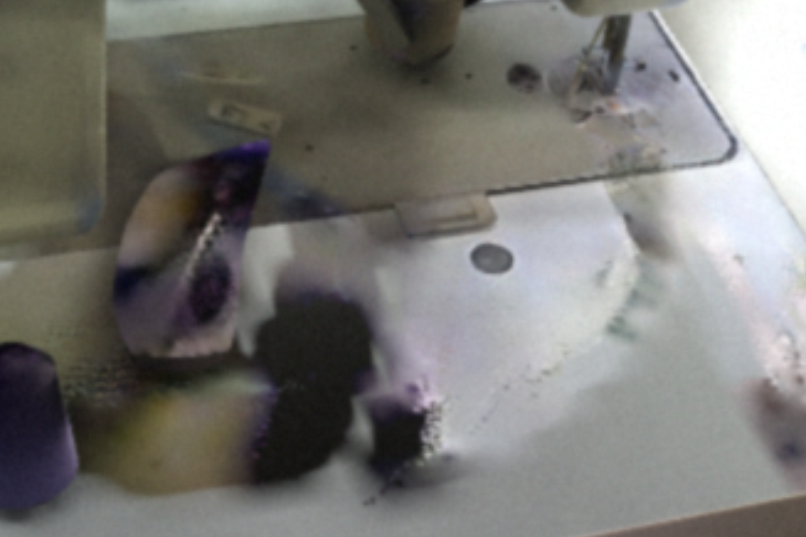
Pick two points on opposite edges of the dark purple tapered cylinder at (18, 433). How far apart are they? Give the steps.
Physical span ≈ 8.2 cm
Opposite edges: (18, 342), (18, 509)
Apparent span = 509 - 342 = 167 px
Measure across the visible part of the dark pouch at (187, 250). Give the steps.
Physical span ≈ 6.6 cm
Opposite edges: (123, 238), (241, 261)
Apparent span = sqrt((241 - 123)^2 + (261 - 238)^2) = 120 px
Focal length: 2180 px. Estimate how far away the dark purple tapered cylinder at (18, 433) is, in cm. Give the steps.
Distance = focal length * physical span / apparent span = 2180 * 8.2 / 167 = 107.0 cm
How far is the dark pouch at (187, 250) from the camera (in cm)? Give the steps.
Distance = focal length * physical span / apparent span = 2180 * 6.6 / 120 = 119.9 cm
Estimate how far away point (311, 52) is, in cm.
139.1
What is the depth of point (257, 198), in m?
1.278
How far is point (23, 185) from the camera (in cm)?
121.1
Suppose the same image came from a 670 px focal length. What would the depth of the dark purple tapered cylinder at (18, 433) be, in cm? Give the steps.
Distance = focal length * physical span / apparent span = 670 * 8.2 / 167 = 32.9 cm
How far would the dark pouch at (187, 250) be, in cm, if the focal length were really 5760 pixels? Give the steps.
Distance = focal length * physical span / apparent span = 5760 * 6.6 / 120 = 316.8 cm
